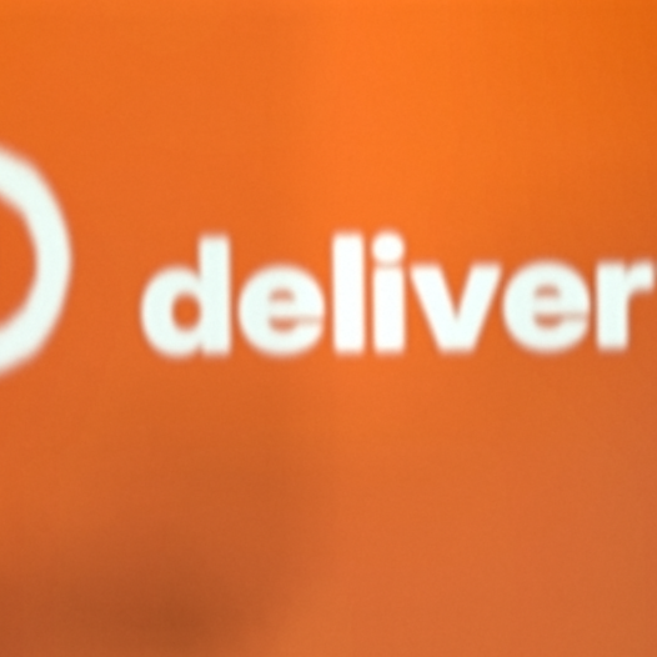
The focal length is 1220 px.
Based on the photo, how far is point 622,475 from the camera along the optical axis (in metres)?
0.065

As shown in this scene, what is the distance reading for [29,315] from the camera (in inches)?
2.59

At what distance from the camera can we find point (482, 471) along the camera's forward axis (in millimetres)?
65

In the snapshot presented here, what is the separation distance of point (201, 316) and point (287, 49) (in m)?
0.015

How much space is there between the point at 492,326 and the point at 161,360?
0.70 inches

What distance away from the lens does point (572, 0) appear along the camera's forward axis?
6.7 centimetres

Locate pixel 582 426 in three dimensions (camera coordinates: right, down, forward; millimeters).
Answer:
(14, 5, 65)

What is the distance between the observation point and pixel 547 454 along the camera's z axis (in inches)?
2.55

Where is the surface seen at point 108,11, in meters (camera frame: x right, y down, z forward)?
(-0.012, -0.017, 0.067)

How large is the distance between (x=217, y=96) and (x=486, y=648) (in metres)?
0.033

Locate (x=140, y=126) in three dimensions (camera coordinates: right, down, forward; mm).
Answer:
(-10, -11, 66)

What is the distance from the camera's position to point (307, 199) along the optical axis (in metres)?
0.066

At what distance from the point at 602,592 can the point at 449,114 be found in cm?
2.7

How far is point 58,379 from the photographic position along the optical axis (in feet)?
0.215

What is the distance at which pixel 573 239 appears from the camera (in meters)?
0.066

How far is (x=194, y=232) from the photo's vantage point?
0.066 m
